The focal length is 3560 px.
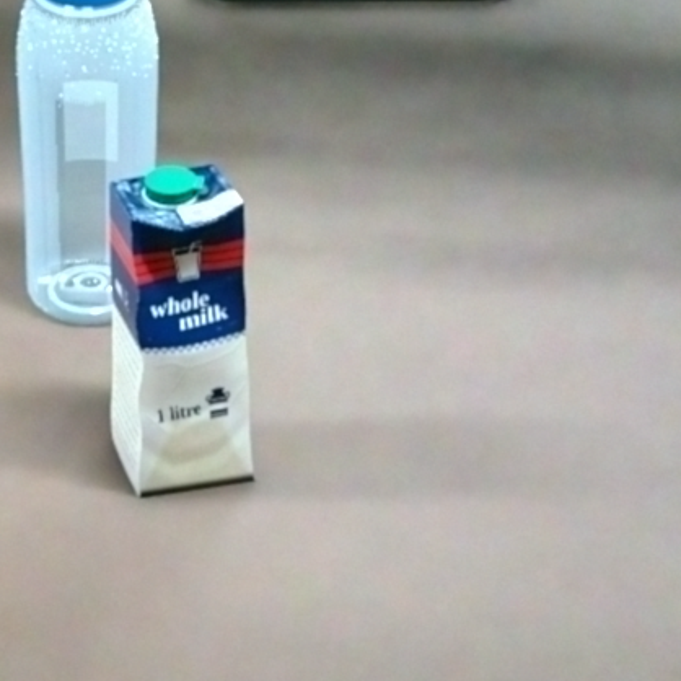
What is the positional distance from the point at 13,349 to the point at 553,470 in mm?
357

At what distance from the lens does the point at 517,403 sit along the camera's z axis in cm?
222.7

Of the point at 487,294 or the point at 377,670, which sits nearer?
the point at 377,670

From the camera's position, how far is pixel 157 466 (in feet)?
6.967

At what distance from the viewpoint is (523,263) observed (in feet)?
7.746

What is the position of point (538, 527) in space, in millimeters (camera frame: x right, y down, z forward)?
(118, 111, 2121)

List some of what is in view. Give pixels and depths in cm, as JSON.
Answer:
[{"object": "clear bottle", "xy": [64, 139], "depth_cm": 220.2}, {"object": "milk carton", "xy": [153, 401], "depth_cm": 209.5}]

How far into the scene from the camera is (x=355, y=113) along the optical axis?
2.517 metres

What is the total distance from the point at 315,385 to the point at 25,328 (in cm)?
19.5

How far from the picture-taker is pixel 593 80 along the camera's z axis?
100.94 inches

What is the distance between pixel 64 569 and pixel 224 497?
0.117m

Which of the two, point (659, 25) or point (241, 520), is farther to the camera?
point (659, 25)

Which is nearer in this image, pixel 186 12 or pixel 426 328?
pixel 426 328

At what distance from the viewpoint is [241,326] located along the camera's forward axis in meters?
2.090

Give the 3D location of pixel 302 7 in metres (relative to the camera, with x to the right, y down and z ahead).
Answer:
(-0.028, -0.248, 2.643)

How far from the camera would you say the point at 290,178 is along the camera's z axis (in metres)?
2.442

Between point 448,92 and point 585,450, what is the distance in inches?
17.32

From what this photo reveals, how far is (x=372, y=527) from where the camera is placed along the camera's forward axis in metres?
2.117
